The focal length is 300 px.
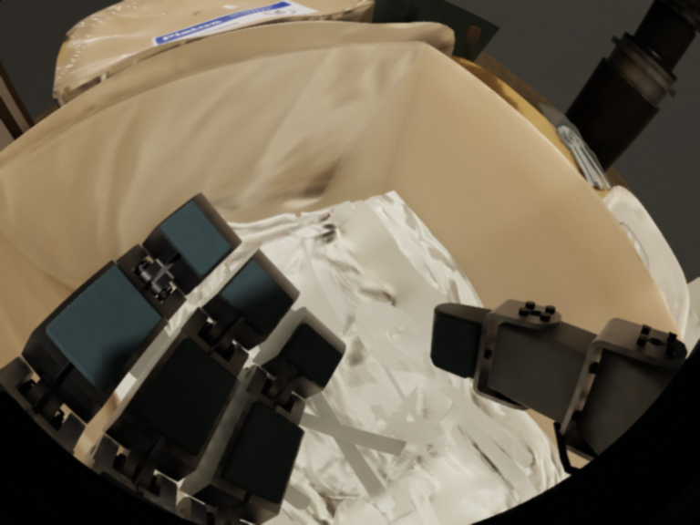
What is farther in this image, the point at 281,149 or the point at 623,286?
the point at 281,149

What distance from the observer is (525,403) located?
0.084 meters

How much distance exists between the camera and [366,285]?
15.2 centimetres

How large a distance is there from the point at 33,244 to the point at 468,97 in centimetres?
19.2

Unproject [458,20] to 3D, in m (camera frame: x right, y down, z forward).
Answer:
(0.326, -0.725, 0.655)

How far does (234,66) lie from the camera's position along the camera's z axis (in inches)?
3.15

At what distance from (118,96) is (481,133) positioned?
0.448ft

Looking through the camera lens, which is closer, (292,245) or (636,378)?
(636,378)

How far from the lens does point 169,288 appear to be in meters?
0.089

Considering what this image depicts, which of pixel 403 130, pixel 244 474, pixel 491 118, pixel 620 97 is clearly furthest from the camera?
pixel 620 97

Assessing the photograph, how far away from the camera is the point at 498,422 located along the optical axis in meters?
0.147

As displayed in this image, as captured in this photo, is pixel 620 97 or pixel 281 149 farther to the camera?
pixel 620 97

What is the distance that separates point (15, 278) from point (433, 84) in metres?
0.191

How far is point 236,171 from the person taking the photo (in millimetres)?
118

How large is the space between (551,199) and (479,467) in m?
0.136

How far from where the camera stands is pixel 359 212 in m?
0.167

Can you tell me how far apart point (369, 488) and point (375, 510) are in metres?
0.018

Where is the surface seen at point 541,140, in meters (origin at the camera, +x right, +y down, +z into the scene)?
(0.067, -0.043, 0.084)

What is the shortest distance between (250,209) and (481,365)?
0.125 metres

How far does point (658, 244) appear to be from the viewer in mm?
190

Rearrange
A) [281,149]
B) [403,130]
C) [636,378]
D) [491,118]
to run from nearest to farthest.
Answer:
[636,378] < [491,118] < [281,149] < [403,130]

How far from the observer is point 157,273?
3.47 inches

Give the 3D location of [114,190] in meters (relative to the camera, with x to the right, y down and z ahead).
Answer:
(-0.090, -0.028, 0.088)
